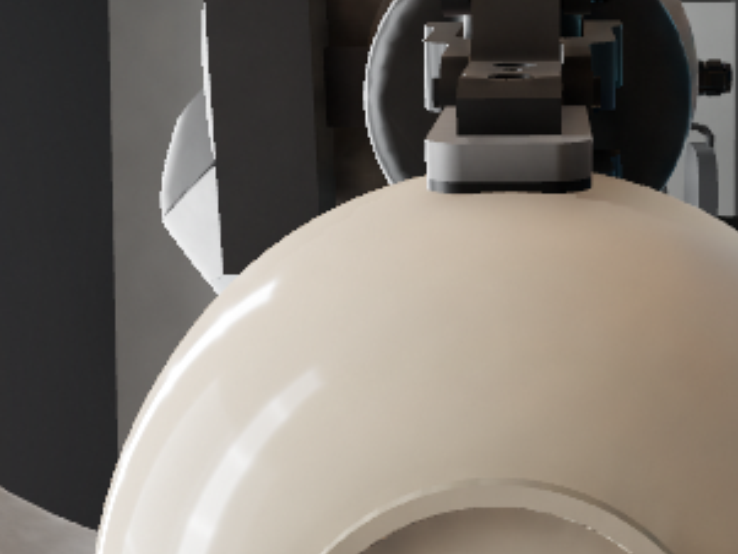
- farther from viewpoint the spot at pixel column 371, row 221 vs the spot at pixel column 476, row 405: spot at pixel column 371, row 221
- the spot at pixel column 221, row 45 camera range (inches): 12.6
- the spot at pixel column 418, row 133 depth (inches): 11.6
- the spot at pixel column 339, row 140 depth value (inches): 13.7
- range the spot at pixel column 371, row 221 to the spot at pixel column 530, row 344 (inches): 1.4
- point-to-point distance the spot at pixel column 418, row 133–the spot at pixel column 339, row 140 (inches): 2.3
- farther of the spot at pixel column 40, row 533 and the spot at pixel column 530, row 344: spot at pixel column 40, row 533
